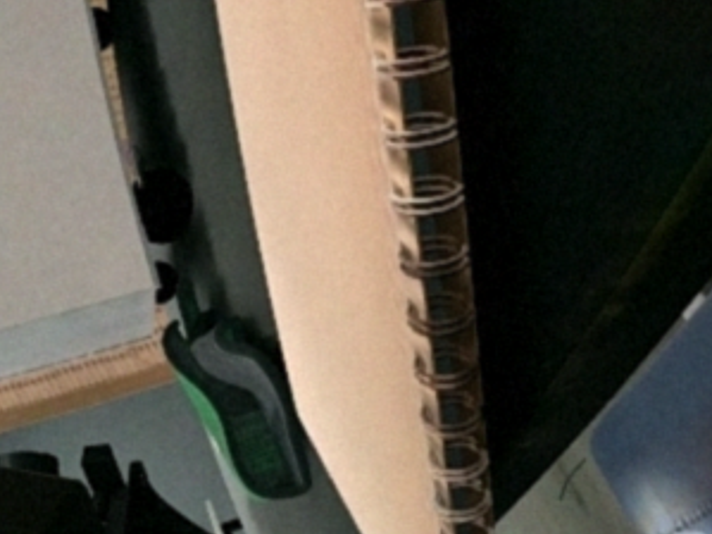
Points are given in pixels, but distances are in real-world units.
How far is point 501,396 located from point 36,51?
39.7 cm

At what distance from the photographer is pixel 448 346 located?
0.397ft

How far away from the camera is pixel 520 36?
9.5cm

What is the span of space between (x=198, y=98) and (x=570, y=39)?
0.930 feet

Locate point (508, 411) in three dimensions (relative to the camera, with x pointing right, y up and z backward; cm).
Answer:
(2.6, -2.5, -13.3)

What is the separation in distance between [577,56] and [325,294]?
9.9cm

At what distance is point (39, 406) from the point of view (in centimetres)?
127.3

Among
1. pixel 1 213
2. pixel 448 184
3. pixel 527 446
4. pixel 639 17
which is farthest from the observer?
pixel 1 213

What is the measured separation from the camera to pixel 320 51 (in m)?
0.13

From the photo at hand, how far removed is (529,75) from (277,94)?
8.3cm

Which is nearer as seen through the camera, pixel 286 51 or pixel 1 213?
pixel 286 51

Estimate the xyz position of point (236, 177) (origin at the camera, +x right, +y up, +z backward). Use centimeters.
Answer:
(-4.7, 3.5, -30.8)

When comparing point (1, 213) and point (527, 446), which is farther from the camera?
point (1, 213)

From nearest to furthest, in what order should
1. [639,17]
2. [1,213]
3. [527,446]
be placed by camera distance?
[639,17], [527,446], [1,213]

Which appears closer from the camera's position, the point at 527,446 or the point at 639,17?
the point at 639,17

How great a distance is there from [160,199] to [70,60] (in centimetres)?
9.9

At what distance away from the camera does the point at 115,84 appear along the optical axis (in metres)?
1.39

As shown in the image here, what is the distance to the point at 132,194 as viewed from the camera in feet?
1.45

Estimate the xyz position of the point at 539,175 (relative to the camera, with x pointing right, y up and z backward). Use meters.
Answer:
(0.024, 0.012, -0.101)

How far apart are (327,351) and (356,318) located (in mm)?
41

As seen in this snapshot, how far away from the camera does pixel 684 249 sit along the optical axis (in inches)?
3.66

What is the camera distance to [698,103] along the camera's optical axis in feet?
0.23

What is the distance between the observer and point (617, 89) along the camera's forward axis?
81mm
